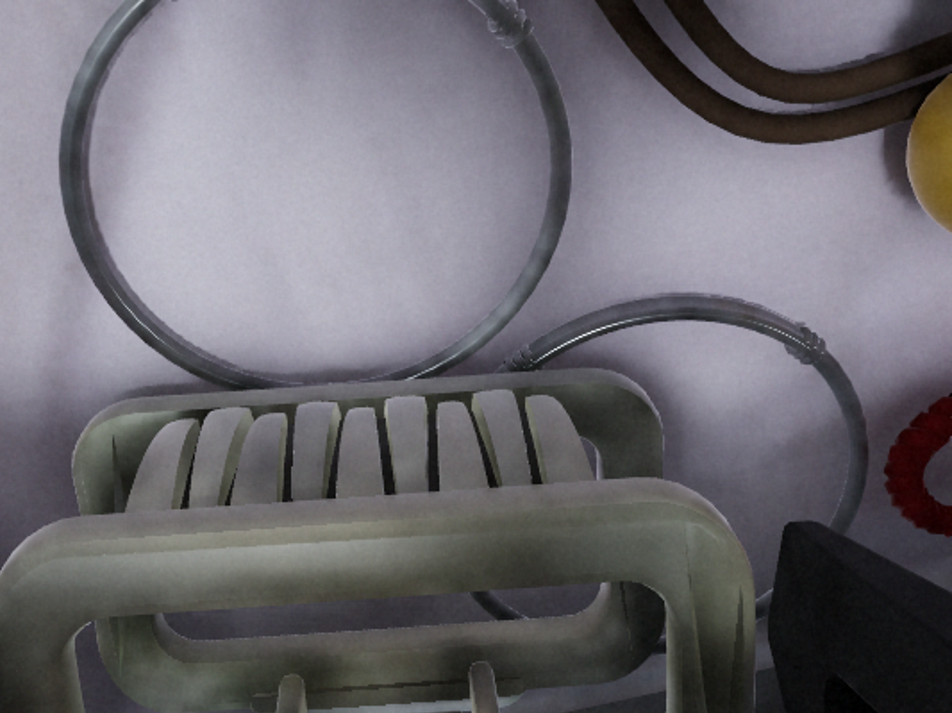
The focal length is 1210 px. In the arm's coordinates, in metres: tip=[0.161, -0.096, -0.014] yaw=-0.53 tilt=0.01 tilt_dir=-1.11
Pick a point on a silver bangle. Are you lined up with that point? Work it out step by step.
Silver bangle: at (72, 149)
Going straight down, the gripper lands at: (382, 499)
Error right in the image ≈ -0.025 m
Error up in the image ≈ 0.041 m
Image right, in the arm's axes = (cos(yaw), sin(yaw)) = (cos(-0.53), sin(-0.53)) = (0.863, -0.506)
Image up, in the arm's axes = (-sin(yaw), cos(yaw)) = (0.506, 0.863)
Move = error right * image right + error up * image up = -0.025 * (0.863, -0.506) + 0.041 * (0.506, 0.863) = (-0.001, 0.048) m
Goal = tip + move = (0.161, -0.096) + (-0.001, 0.048) = (0.160, -0.048) m
Length of the move = sqrt((-0.001)^2 + 0.048^2) = 0.048 m
Lined up (within 0.02 m)? 0.048 >= 0.02, so no
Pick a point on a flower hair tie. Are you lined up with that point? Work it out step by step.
Flower hair tie: at (849, 124)
Going straight down, the gripper lands at: (382, 499)
Error right in the image ≈ 0.042 m
Error up in the image ≈ 0.041 m
Image right, in the arm's axes = (cos(yaw), sin(yaw)) = (cos(-0.53), sin(-0.53)) = (0.863, -0.506)
Image up, in the arm's axes = (-sin(yaw), cos(yaw)) = (0.506, 0.863)
Move = error right * image right + error up * image up = 0.042 * (0.863, -0.506) + 0.041 * (0.506, 0.863) = (0.057, 0.014) m
Goal = tip + move = (0.161, -0.096) + (0.057, 0.014) = (0.218, -0.082) m
Length of the move = sqrt(0.057^2 + 0.014^2) = 0.059 m
Lined up (within 0.02 m)? 0.059 >= 0.02, so no
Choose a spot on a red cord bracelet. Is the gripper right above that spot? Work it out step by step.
Red cord bracelet: at (933, 515)
Going straight down, the gripper lands at: (382, 499)
Error right in the image ≈ 0.056 m
Error up in the image ≈ 0.000 m
Image right, in the arm's axes = (cos(yaw), sin(yaw)) = (cos(-0.53), sin(-0.53)) = (0.863, -0.506)
Image up, in the arm's axes = (-sin(yaw), cos(yaw)) = (0.506, 0.863)
Move = error right * image right + error up * image up = 0.056 * (0.863, -0.506) + 0.000 * (0.506, 0.863) = (0.048, -0.028) m
Goal = tip + move = (0.161, -0.096) + (0.048, -0.028) = (0.209, -0.124) m
Length of the move = sqrt(0.048^2 + (-0.028)^2) = 0.056 m
Lined up (within 0.02 m)? 0.056 >= 0.02, so no
